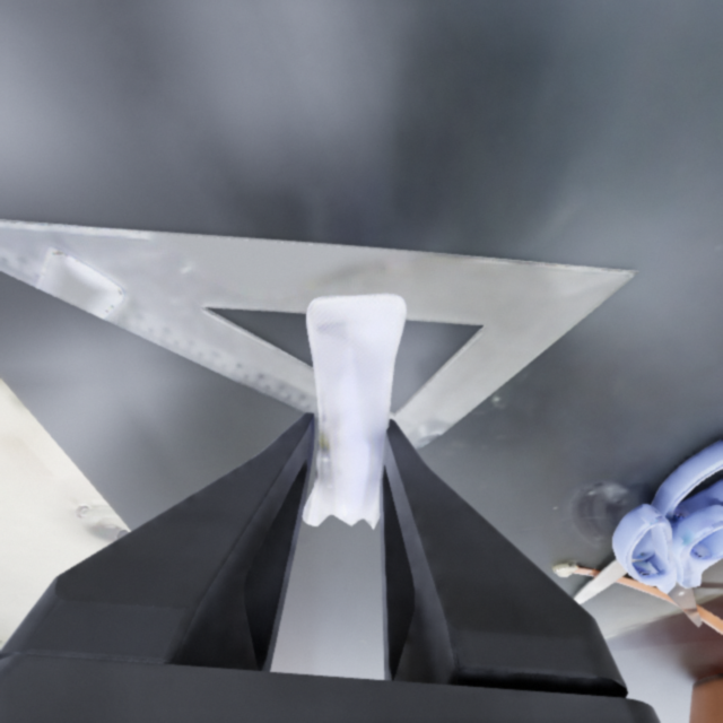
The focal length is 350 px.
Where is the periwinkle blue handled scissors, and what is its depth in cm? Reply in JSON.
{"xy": [677, 558], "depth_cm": 18.2}
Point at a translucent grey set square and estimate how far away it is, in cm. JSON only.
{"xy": [156, 268], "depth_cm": 12.1}
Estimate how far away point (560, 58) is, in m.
0.09
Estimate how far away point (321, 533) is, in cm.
22.8
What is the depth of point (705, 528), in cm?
16.7
